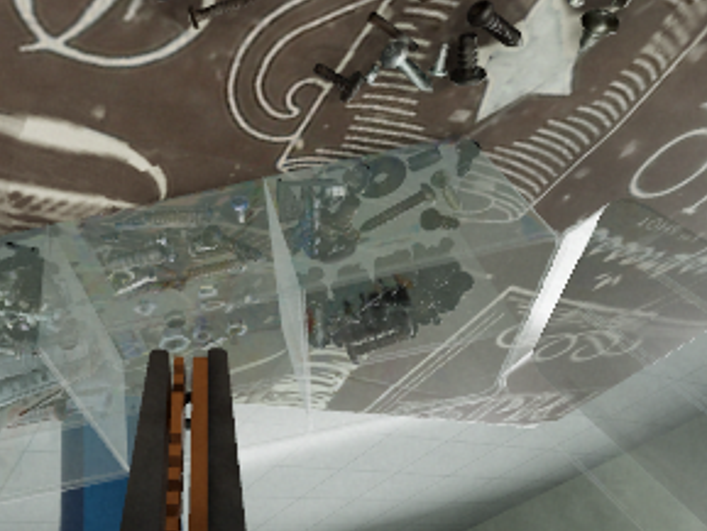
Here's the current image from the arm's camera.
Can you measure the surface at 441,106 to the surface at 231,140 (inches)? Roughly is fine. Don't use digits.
two inches
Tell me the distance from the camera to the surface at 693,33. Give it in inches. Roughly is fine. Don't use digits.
six inches
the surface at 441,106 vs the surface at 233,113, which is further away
the surface at 441,106
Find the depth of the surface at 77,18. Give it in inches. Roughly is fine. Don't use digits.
four inches
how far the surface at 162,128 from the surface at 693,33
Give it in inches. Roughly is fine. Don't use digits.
five inches
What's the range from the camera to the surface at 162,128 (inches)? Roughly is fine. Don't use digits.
five inches
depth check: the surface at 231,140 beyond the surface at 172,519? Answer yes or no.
yes
